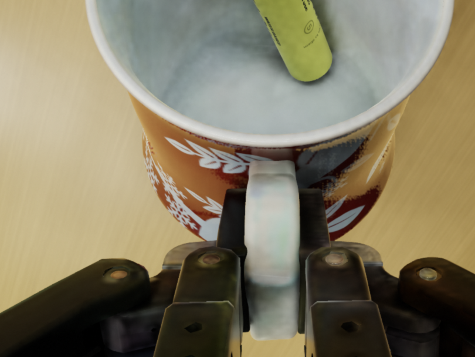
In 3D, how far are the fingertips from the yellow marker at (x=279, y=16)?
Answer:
7.2 cm
